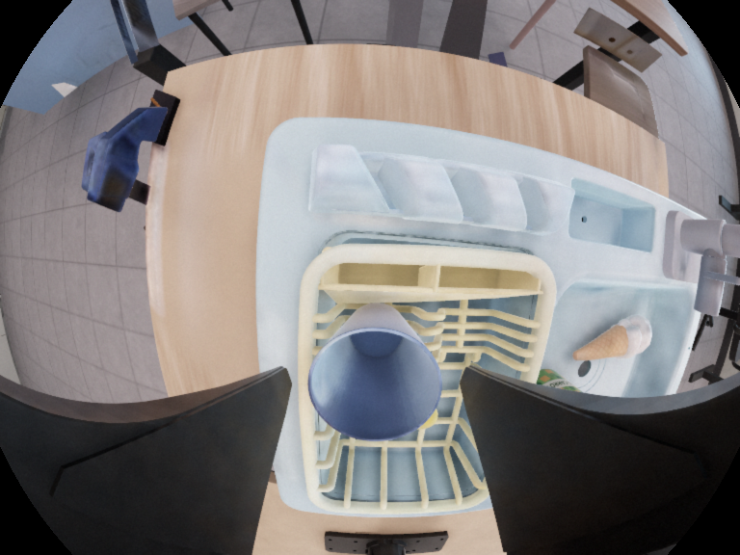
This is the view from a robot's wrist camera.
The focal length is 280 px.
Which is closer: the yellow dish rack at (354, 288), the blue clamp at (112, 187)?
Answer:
The yellow dish rack
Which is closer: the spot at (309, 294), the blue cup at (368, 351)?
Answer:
The spot at (309, 294)
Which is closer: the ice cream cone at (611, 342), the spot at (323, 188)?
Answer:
The spot at (323, 188)
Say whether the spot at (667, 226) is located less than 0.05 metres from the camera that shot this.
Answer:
No
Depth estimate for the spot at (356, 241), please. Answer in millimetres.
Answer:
181 millimetres
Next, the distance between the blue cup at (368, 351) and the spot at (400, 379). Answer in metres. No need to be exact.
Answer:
0.03 metres
